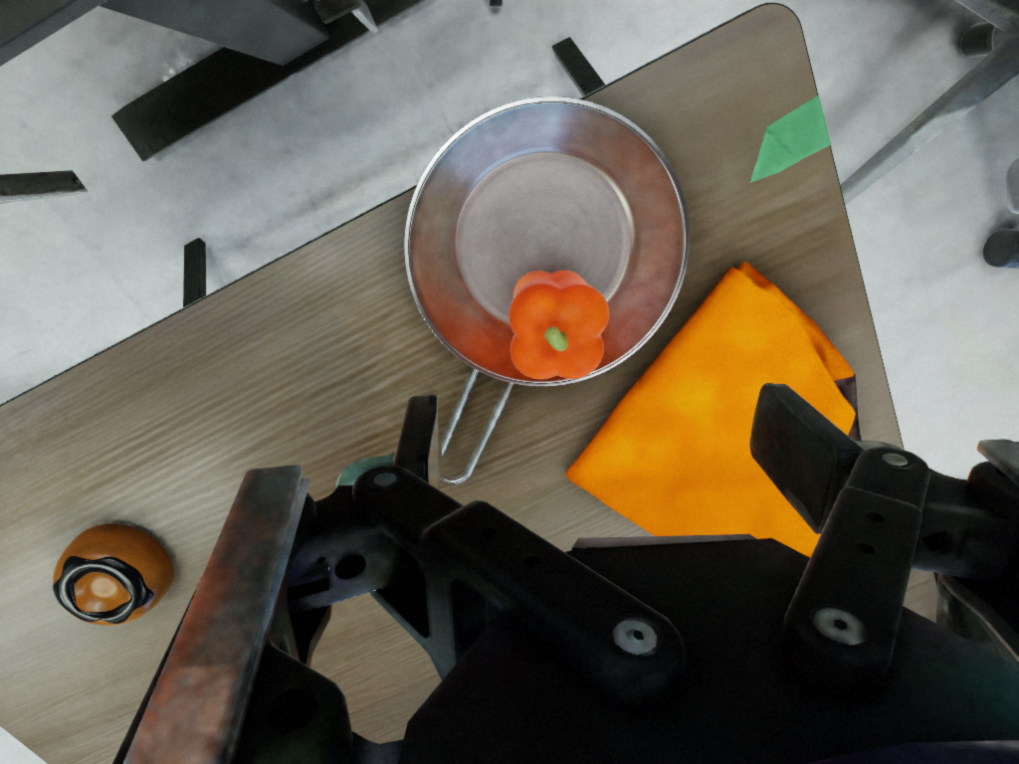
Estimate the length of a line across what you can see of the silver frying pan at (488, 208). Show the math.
Real span ~ 13.5 cm
Edges: (416, 303), (688, 259)
Apparent span = sqrt((688 - 416)**2 + (303 - 259)**2) = 276 px
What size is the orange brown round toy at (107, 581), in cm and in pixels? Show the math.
Real span ~ 6.0 cm
Edges: (78, 618), (146, 533)
Apparent span = sqrt((146 - 78)**2 + (618 - 533)**2) = 109 px
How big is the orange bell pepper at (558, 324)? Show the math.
Real span ~ 4.3 cm
Edges: (510, 324), (606, 324)
Apparent span = 606 - 510 = 96 px
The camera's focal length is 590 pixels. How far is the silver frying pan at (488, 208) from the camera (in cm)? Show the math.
Depth = focal length * real span / apparent span = 590 * 13.5 / 276 = 28.9 cm
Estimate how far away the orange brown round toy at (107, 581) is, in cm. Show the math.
Depth = focal length * real span / apparent span = 590 * 6.0 / 109 = 32.5 cm
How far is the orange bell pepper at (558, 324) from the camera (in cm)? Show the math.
Depth = focal length * real span / apparent span = 590 * 4.3 / 96 = 26.4 cm
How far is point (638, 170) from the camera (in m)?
0.280
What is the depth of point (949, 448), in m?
1.191
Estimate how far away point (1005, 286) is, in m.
1.056
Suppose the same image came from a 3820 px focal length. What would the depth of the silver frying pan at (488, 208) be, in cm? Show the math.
Depth = focal length * real span / apparent span = 3820 * 13.5 / 276 = 186.8 cm
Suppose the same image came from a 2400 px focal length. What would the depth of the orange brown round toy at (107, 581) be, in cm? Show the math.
Depth = focal length * real span / apparent span = 2400 * 6.0 / 109 = 132.1 cm
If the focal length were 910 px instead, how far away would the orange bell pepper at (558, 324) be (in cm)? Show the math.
Depth = focal length * real span / apparent span = 910 * 4.3 / 96 = 40.8 cm
